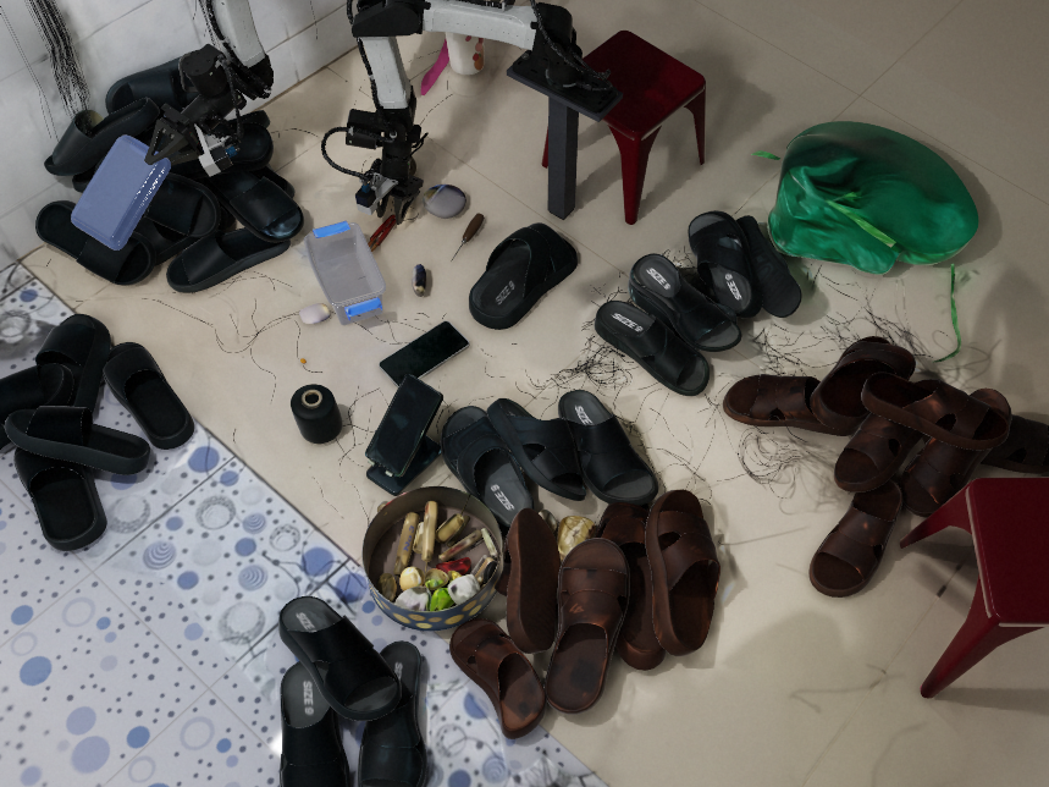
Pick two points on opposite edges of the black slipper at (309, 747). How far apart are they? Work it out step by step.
True size ~ 9.2 cm
Opposite edges: (282, 747), (344, 747)
Apparent size = 344 - 282 = 62 px
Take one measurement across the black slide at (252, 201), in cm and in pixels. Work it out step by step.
True size ~ 10.6 cm
Opposite edges: (236, 218), (272, 182)
Apparent size = sqrt((272 - 236)**2 + (218 - 182)**2) = 51 px
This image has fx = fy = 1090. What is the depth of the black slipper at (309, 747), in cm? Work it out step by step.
Distance = focal length * true size / apparent size = 1090 * 9.2 / 62 = 161.7 cm
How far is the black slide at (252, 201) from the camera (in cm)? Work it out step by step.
Distance = focal length * true size / apparent size = 1090 * 10.6 / 51 = 226.5 cm
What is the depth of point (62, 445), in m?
1.852
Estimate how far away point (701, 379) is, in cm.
209.5
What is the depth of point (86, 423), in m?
1.921
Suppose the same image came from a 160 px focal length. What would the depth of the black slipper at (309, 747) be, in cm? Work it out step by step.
Distance = focal length * true size / apparent size = 160 * 9.2 / 62 = 23.7 cm
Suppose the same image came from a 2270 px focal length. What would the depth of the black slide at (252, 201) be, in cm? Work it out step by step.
Distance = focal length * true size / apparent size = 2270 * 10.6 / 51 = 471.8 cm
